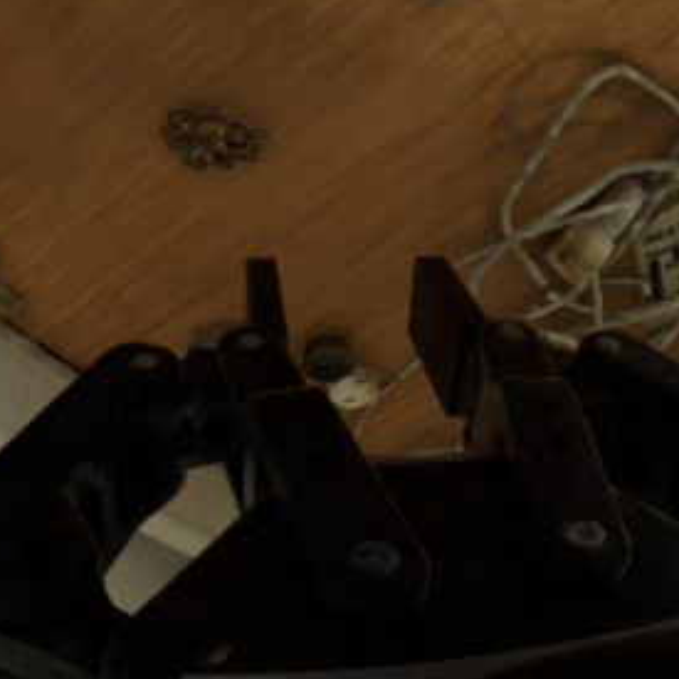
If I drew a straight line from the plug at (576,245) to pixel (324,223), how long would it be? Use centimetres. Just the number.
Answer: 11
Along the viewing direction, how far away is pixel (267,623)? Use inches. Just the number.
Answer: 3
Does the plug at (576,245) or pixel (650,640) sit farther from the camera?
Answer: plug at (576,245)
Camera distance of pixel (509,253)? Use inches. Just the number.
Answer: 13
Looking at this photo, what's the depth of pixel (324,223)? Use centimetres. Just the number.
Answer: 30
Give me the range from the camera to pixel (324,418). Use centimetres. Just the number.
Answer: 10
